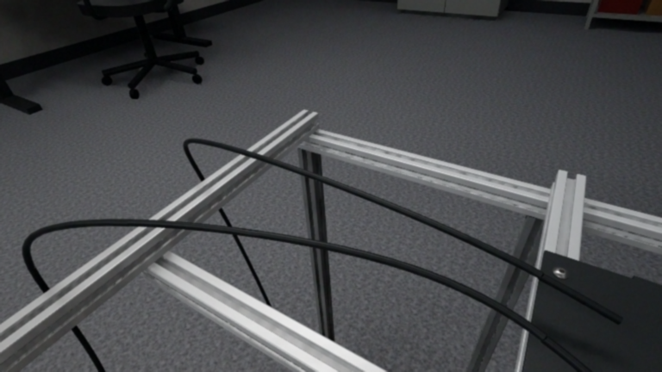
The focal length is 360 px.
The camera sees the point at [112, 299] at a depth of 983 mm.
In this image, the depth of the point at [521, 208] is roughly 310 mm.
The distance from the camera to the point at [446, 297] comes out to 940 mm.
